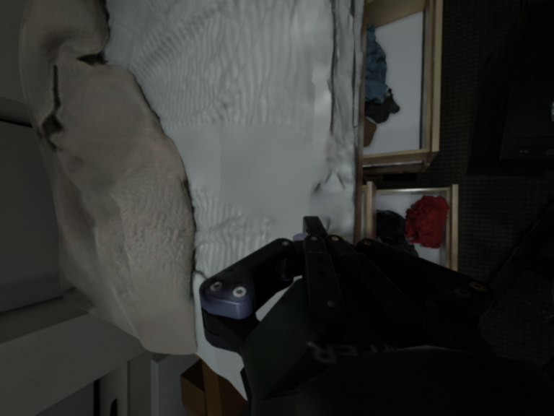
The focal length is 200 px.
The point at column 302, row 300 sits 0.081 m from the camera.
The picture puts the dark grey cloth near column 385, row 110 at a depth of 0.849 m.
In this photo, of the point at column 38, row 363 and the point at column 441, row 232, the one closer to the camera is the point at column 441, row 232.
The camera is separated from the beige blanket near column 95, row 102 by 0.725 m.
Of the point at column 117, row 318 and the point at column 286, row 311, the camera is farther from the point at column 117, row 318.
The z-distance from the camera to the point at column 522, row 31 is 0.729 m.
